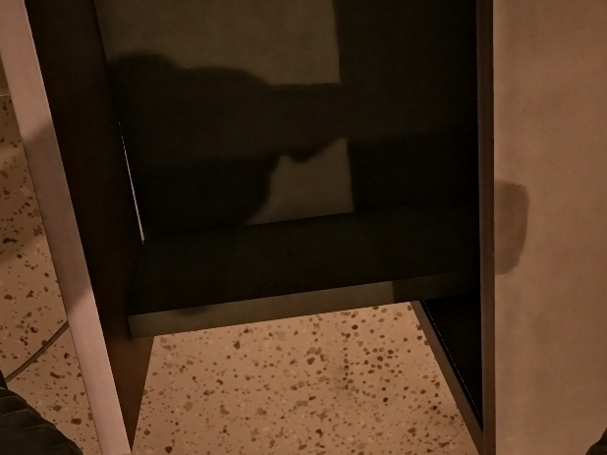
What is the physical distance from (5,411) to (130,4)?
1.226ft

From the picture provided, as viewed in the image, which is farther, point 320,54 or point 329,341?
point 329,341

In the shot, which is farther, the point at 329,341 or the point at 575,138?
the point at 329,341

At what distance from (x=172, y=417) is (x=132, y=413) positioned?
0.964 metres

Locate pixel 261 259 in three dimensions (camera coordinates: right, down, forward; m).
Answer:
(-0.026, 0.021, 0.450)

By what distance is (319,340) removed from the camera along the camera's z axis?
1268 mm

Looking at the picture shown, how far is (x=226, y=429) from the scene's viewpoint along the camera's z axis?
133.2cm

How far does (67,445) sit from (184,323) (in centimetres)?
32.5

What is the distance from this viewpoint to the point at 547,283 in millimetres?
240

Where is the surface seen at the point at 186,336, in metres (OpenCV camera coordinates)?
(-0.205, 0.190, 1.237)

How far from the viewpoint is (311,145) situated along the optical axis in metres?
0.478

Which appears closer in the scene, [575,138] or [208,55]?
[575,138]

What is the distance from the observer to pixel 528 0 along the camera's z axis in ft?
0.652

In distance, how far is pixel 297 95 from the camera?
1.516ft

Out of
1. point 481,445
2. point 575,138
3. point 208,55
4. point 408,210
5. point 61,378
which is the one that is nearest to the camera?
point 575,138

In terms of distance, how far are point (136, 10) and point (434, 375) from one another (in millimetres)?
1046

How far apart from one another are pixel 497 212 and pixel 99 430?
0.244m

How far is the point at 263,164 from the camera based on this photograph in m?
0.480

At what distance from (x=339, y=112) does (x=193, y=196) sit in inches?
4.49

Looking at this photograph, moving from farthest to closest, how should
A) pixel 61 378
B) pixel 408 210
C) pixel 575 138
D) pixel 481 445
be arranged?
pixel 61 378
pixel 408 210
pixel 481 445
pixel 575 138

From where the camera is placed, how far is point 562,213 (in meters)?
0.229

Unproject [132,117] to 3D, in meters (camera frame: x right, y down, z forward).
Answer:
(-0.110, -0.071, 0.457)

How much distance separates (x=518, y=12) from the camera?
200mm
